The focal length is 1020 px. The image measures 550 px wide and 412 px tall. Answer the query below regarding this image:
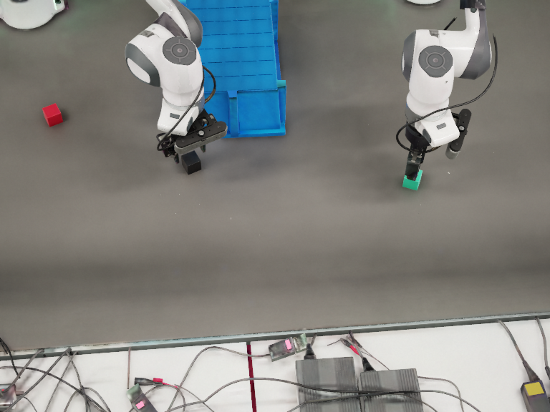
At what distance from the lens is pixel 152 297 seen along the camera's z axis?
2.196 meters

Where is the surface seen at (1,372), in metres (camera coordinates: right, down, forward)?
(-0.567, 0.345, 2.102)

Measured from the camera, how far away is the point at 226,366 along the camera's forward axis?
2.114 meters

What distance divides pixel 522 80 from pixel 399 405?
3.196ft

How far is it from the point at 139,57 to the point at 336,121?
57.9cm

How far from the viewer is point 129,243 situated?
89.46 inches

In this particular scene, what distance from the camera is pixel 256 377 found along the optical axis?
210.1 centimetres

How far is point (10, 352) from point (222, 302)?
1.489 feet

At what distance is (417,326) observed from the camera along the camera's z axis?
2175mm

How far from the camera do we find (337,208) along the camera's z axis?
2331 mm

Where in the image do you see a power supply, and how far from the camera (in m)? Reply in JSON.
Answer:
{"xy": [410, 378], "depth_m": 2.040}

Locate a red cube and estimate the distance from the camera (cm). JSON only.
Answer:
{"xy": [49, 112], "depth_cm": 243.8}

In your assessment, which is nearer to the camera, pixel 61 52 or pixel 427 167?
pixel 427 167

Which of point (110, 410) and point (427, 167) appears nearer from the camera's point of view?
point (110, 410)

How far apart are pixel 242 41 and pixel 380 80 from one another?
37.5 centimetres

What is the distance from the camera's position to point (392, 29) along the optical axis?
2.650 m

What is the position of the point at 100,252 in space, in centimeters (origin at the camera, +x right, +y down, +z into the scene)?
(-38.8, 10.3, 225.9)

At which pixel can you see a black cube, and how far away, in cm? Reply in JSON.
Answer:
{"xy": [193, 159], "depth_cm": 236.3}

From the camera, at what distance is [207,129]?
218.1cm

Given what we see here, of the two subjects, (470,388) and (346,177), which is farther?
(346,177)
